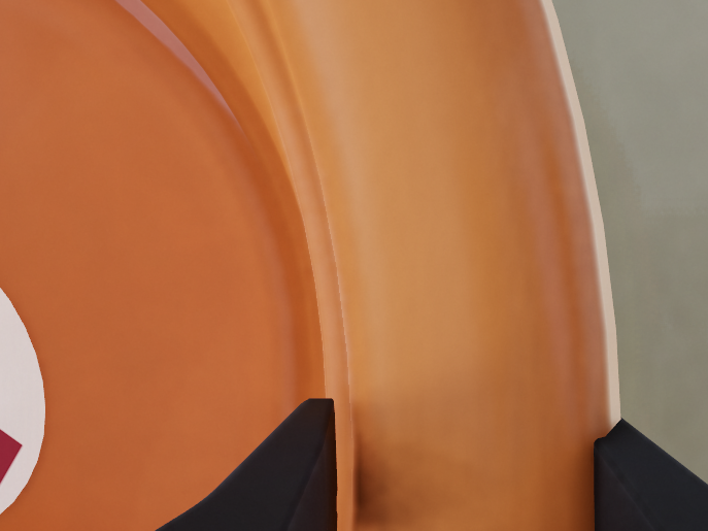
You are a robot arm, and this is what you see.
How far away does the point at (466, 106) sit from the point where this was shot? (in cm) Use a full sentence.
The point at (466, 106) appears at a camera distance of 11.3cm.
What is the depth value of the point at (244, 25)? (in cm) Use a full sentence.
From the look of it, the point at (244, 25) is 15.2cm from the camera.
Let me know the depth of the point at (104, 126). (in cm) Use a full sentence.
The distance between the lens and the point at (104, 126) is 24.6cm.
